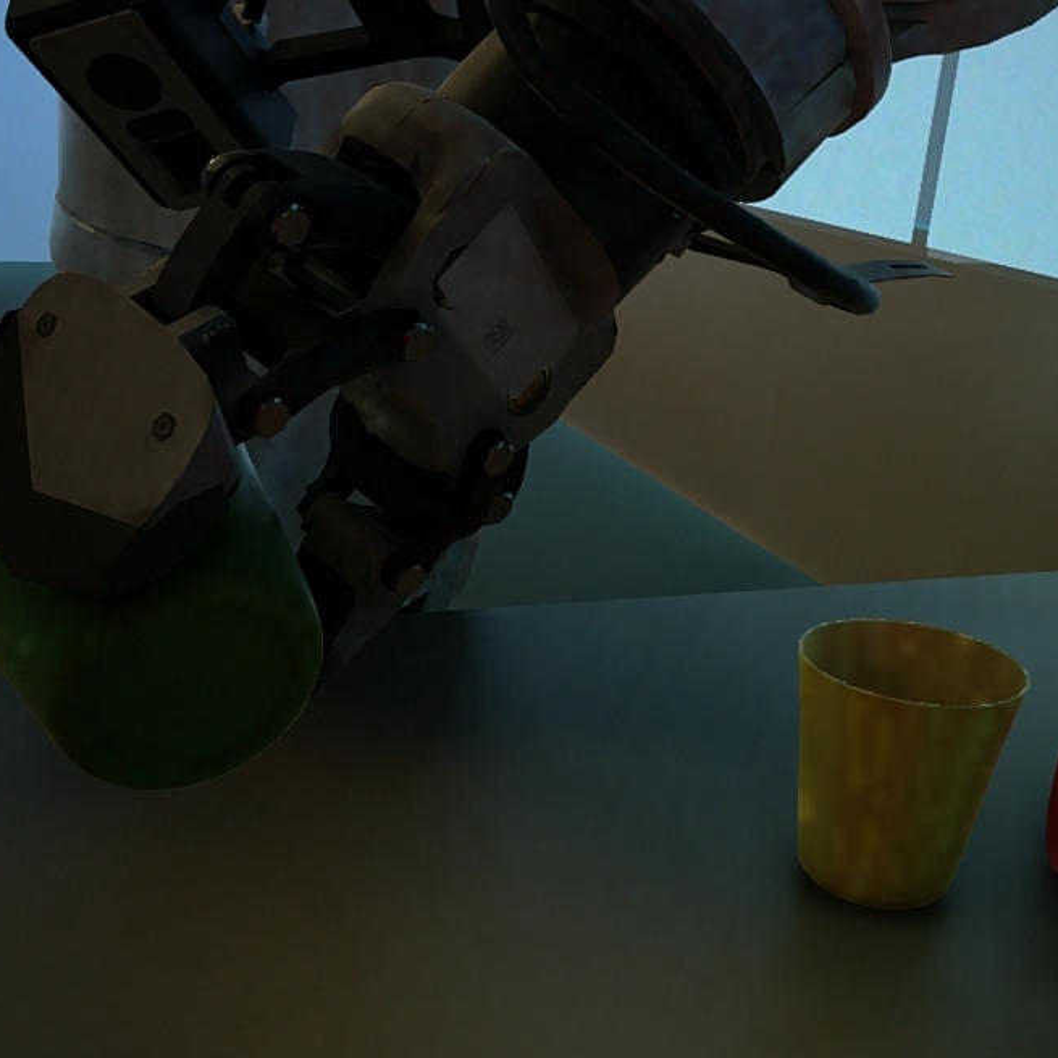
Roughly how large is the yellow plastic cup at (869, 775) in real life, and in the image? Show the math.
Real span ≈ 10.5 cm
Edge pixels: (825, 889), (929, 625)
Apparent span = √((929 - 825)² + (889 - 625)²) = 284 px
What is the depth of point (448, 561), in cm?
89.0
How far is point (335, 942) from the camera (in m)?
0.495
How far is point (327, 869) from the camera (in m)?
0.537
